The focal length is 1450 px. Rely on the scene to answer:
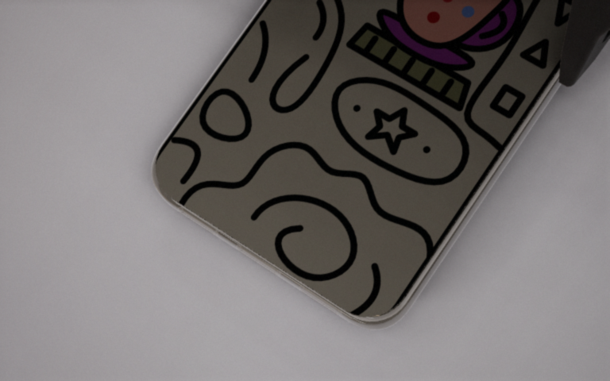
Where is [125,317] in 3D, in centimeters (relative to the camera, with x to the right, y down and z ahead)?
(-4.9, 3.4, 39.2)

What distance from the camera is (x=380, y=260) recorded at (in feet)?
1.205

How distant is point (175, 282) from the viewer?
394 millimetres

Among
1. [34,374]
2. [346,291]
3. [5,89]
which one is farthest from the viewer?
[5,89]

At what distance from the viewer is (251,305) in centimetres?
39.0

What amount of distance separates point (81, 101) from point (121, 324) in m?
0.066

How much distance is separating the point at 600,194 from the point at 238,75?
0.337 ft

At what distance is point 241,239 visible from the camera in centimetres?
37.5

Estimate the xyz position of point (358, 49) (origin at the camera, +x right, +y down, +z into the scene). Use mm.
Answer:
(14, -38, 386)

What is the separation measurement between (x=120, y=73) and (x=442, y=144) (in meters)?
0.099

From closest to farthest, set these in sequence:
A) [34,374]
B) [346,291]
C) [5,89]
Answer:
[346,291] → [34,374] → [5,89]

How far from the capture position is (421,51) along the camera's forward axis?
38.3cm

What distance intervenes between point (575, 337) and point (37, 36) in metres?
0.175

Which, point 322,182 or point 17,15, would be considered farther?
point 17,15

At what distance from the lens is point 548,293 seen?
38.4cm

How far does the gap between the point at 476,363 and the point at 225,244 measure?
75 millimetres

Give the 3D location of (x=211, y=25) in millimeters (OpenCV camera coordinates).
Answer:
(-27, -47, 416)

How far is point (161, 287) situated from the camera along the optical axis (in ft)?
1.293

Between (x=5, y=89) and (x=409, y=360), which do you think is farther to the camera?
(x=5, y=89)

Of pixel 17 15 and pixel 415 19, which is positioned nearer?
pixel 415 19

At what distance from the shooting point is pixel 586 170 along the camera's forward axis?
393 millimetres

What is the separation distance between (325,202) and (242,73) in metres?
0.044

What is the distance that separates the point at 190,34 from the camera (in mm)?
415
